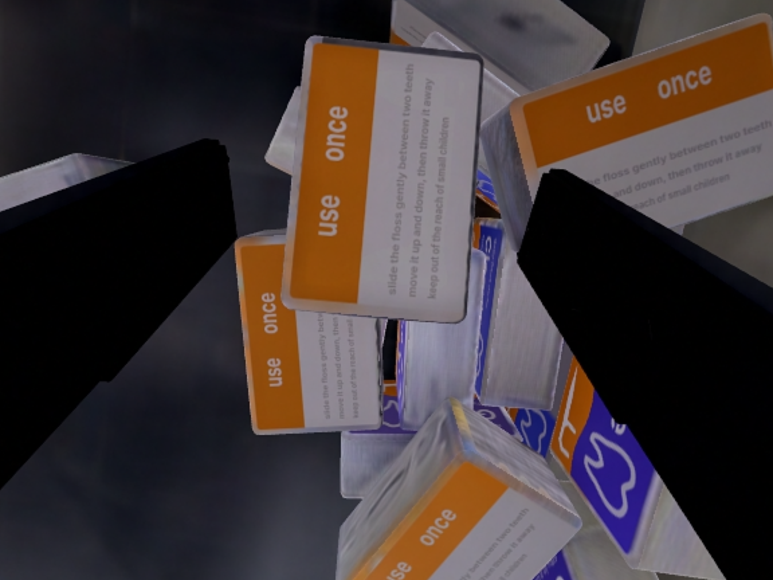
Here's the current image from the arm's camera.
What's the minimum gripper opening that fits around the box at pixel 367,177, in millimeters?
56 millimeters
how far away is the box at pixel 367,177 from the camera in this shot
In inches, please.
4.3 inches
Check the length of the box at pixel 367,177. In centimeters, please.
8.5 centimeters
